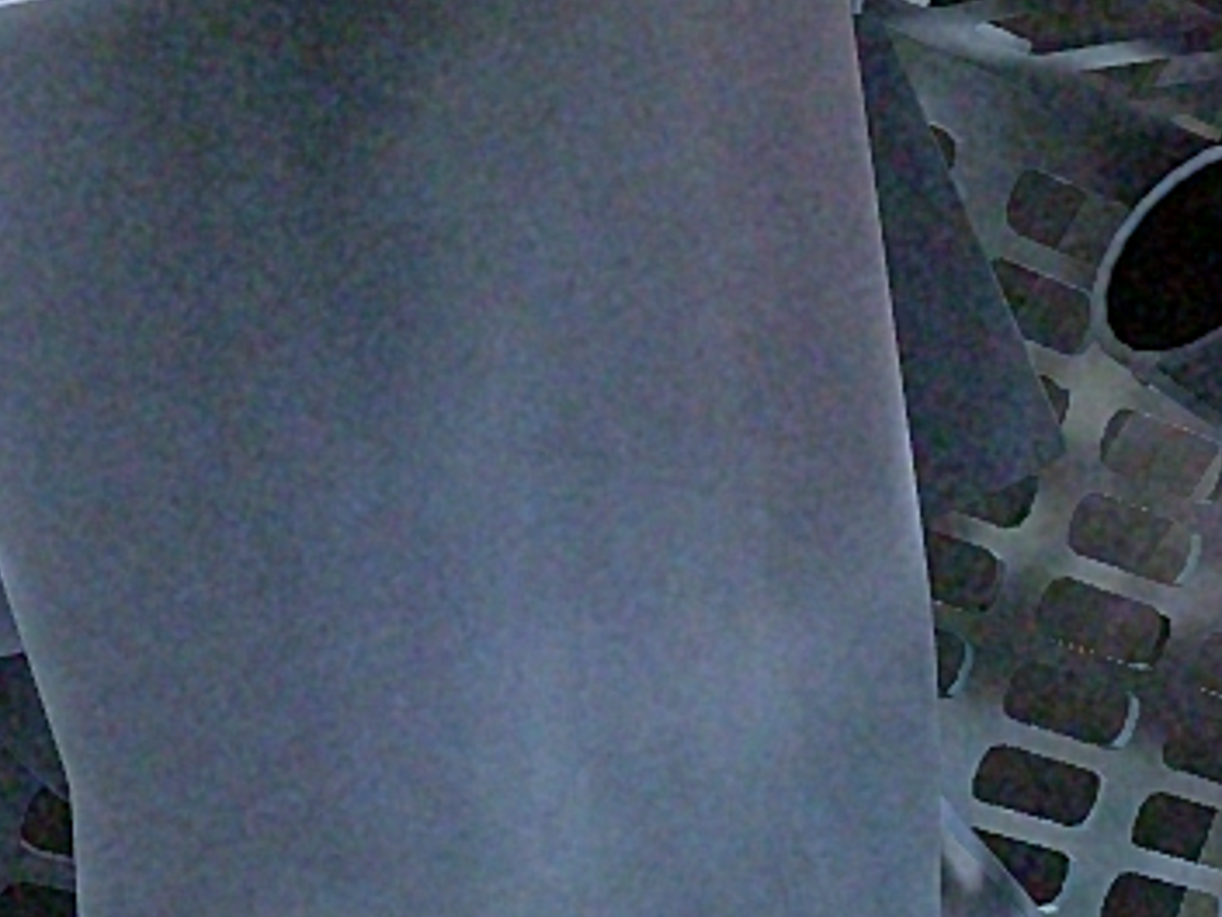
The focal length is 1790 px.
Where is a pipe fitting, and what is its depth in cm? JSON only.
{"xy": [584, 908], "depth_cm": 7.1}
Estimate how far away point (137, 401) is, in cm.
6.6
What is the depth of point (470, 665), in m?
0.067
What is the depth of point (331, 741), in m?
0.069
